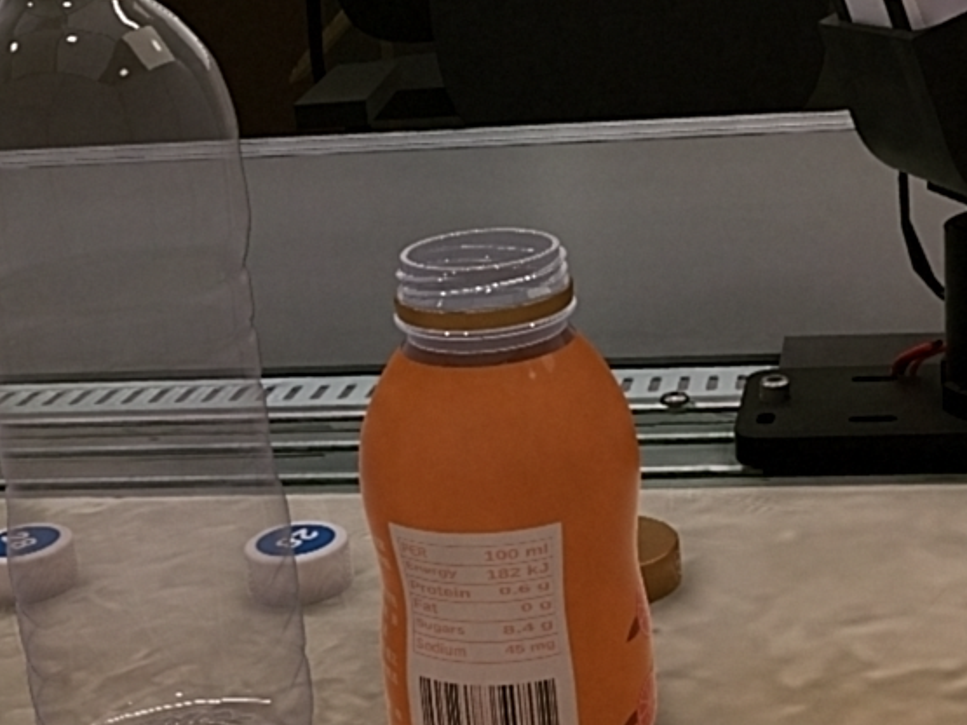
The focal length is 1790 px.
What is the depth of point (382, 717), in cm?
43.8
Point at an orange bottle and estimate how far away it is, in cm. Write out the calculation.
Pixel: (478, 581)
Edges: (366, 519), (639, 500)
Size in pixels = √((639 - 366)² + (519 - 500)²) = 274 px
Real size ≈ 5.9 cm
Depth = focal length × real size / size in pixels = 1790 × 5.9 / 274 = 38.5 cm
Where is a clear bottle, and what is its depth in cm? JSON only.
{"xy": [128, 607], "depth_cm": 38.1}
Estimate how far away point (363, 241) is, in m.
0.92
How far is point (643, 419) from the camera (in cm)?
63.4
